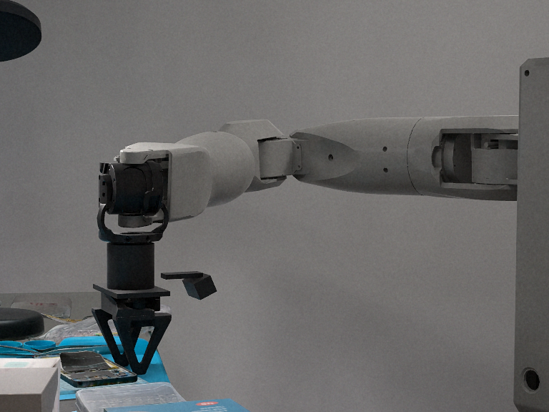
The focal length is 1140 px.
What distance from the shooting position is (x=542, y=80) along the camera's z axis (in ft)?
4.42

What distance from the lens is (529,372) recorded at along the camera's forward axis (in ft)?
4.64

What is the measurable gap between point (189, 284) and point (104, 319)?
11.2 centimetres

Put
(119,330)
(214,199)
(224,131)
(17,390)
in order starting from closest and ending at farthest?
1. (17,390)
2. (119,330)
3. (214,199)
4. (224,131)

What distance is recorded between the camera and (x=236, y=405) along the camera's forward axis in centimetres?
83.3

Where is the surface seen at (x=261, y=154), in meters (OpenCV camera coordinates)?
(-0.019, -0.077, 1.723)

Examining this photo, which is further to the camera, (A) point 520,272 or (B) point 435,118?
(B) point 435,118

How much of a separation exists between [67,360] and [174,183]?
25.0 centimetres

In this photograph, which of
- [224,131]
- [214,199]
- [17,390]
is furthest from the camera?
[224,131]

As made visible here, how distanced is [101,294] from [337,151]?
1.551 ft

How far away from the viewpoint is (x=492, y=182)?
1.53 metres

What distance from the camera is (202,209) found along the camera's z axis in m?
1.48

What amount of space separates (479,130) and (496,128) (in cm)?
2.8

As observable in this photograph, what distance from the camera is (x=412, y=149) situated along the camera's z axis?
5.246ft

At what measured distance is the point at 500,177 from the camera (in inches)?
59.78

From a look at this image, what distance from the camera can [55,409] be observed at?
742mm

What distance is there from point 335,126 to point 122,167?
0.45m

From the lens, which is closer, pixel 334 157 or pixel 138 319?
pixel 138 319

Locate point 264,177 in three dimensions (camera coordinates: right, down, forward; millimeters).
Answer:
(-15, -43, 1729)

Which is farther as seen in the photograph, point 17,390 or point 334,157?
point 334,157

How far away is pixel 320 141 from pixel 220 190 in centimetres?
23.4

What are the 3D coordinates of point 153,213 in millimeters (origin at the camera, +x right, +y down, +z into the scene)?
(-145, 9, 1370)

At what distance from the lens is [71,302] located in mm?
1921
